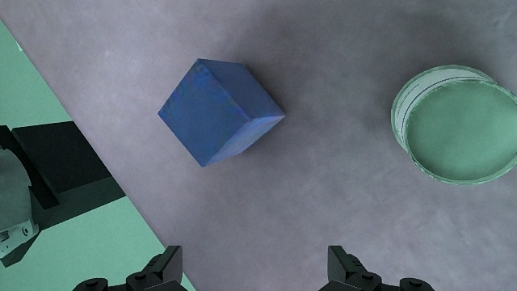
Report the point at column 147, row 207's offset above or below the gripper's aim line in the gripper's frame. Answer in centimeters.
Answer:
Down 2.7 centimeters
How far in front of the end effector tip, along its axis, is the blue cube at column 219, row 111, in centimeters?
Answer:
7.1 centimeters
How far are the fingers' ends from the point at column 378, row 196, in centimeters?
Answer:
15.3 centimeters
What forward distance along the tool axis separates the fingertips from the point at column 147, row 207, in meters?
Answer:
0.231 meters
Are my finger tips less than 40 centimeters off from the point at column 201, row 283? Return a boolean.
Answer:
True
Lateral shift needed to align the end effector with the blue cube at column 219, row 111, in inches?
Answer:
Left 1.2 inches
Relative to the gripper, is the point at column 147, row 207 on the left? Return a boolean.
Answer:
True
